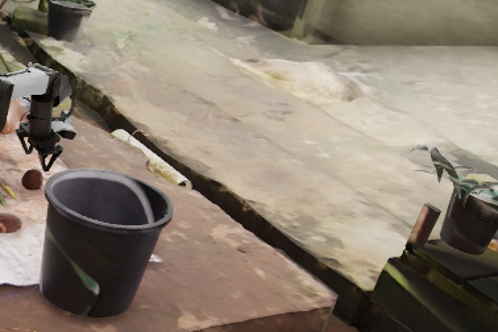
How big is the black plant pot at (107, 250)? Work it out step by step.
Real size ≈ 33.6 cm
Edges: (102, 317), (111, 170)
Size in pixels = √((111 − 102)² + (317 − 170)²) = 147 px
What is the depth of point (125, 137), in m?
3.02
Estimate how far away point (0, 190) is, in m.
2.37
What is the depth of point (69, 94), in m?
2.34
